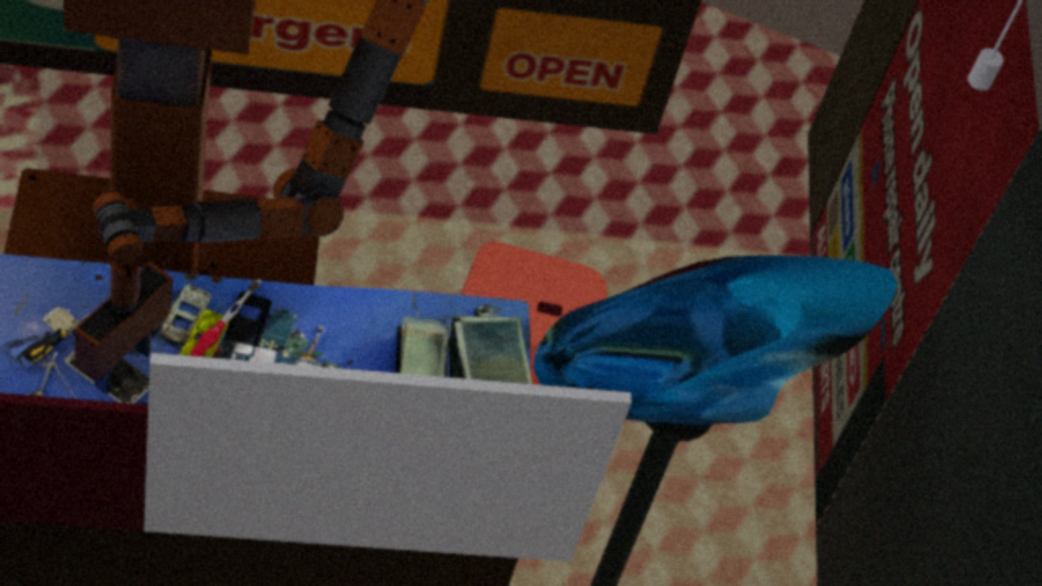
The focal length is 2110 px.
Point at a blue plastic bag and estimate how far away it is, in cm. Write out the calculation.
Pixel: (678, 331)
Edges: (542, 340), (862, 340)
Size in the image = 862 - 542 = 320 px
Actual size ~ 51.1 cm
Depth = focal length * actual size / size in the image = 2110 * 51.1 / 320 = 336.9 cm
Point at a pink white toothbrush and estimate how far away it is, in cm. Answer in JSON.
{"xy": [214, 337], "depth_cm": 317.5}
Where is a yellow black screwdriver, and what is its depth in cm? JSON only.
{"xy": [43, 344], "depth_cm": 311.2}
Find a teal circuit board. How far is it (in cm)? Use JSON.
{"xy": [274, 331], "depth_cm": 321.9}
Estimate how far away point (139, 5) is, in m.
3.02
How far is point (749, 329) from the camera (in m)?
3.38
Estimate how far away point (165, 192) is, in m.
3.40
